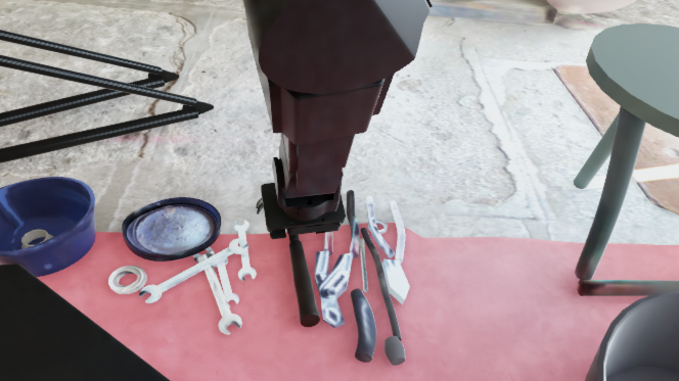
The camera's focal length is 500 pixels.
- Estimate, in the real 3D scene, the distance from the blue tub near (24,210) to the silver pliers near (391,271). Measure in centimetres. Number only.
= 51.2
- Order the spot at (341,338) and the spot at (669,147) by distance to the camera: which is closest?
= spot at (341,338)
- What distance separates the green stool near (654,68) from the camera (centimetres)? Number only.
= 50.5
